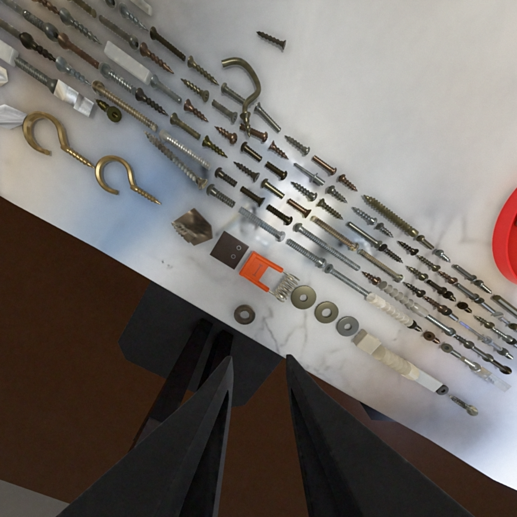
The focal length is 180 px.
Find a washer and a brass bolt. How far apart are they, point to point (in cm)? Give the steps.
Washer: at (246, 307), depth ~ 14.9 cm
Brass bolt: at (353, 245), depth ~ 13.3 cm
Offset in the image plane ~ 9.4 cm
Depth offset = 14.9 - 13.3 = 1.6 cm
Distance = sqrt(offset in the image plane**2 + depth offset**2) = sqrt(9.4**2 + 1.6**2) = 9.5 cm
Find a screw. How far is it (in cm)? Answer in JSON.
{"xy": [169, 139], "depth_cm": 11.5}
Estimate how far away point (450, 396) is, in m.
0.172
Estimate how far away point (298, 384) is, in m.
0.068
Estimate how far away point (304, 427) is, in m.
0.074
